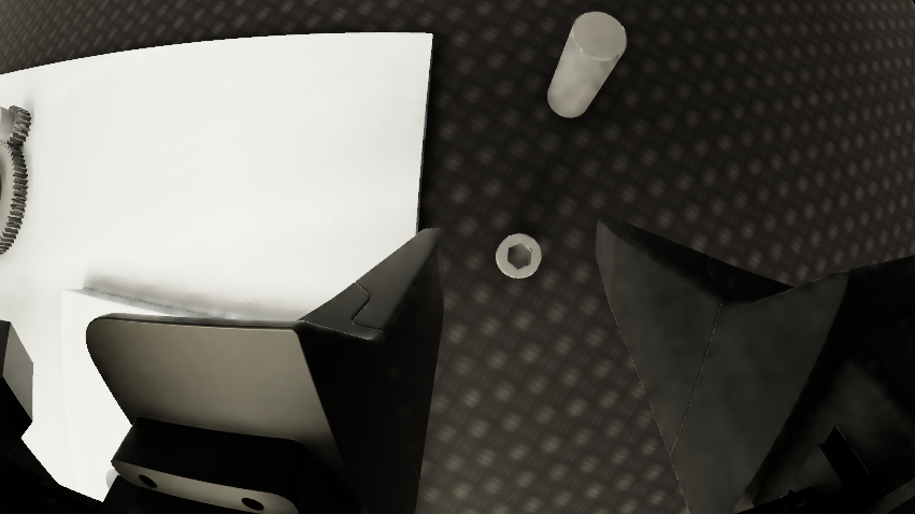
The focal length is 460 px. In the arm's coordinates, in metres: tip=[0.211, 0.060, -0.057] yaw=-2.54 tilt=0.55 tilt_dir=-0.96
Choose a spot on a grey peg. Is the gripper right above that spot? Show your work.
Grey peg: at (588, 70)
Going straight down, the gripper lands at: (512, 249)
Gap right in the image ≈ 0.024 m
Gap up in the image ≈ 0.049 m
Image right, in the arm's axes = (cos(yaw), sin(yaw)) = (cos(-2.54), sin(-2.54)) = (-0.824, -0.566)
Image up, in the arm's axes = (-sin(yaw), cos(yaw)) = (0.566, -0.824)
Move = gap right × image right + gap up × image up = 0.024 × (-0.824, -0.566) + 0.049 × (0.566, -0.824) = (0.008, -0.054) m
New position = tip + move = (0.211, 0.060) + (0.008, -0.054) = (0.219, 0.006) m
Distance to move = √(0.008² + (-0.054)²) = 0.055 m
Lined up (within 0.02 m)? 0.055 ≥ 0.02, so no
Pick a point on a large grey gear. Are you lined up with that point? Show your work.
Large grey gear: at (4, 208)
Going straight down, the gripper lands at: (512, 249)
Gap right in the image ≈ -0.247 m
Gap up in the image ≈ 0.027 m
Image right, in the arm's axes = (cos(yaw), sin(yaw)) = (cos(-2.54), sin(-2.54)) = (-0.824, -0.566)
Image up, in the arm's axes = (-sin(yaw), cos(yaw)) = (0.566, -0.824)
Move = gap right × image right + gap up × image up = -0.247 × (-0.824, -0.566) + 0.027 × (0.566, -0.824) = (0.219, 0.118) m
New position = tip + move = (0.211, 0.060) + (0.219, 0.118) = (0.430, 0.178) m
Distance to move = √(0.219² + 0.118²) = 0.249 m
Lined up (within 0.02 m)? 0.249 ≥ 0.02, so no
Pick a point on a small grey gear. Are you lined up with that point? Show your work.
Small grey gear: at (13, 120)
Going straight down, the gripper lands at: (512, 249)
Gap right in the image ≈ -0.248 m
Gap up in the image ≈ 0.072 m
Image right, in the arm's axes = (cos(yaw), sin(yaw)) = (cos(-2.54), sin(-2.54)) = (-0.824, -0.566)
Image up, in the arm's axes = (-sin(yaw), cos(yaw)) = (0.566, -0.824)
Move = gap right × image right + gap up × image up = -0.248 × (-0.824, -0.566) + 0.072 × (0.566, -0.824) = (0.245, 0.081) m
New position = tip + move = (0.211, 0.060) + (0.245, 0.081) = (0.456, 0.141) m
Distance to move = √(0.245² + 0.081²) = 0.258 m
Lined up (within 0.02 m)? 0.258 ≥ 0.02, so no
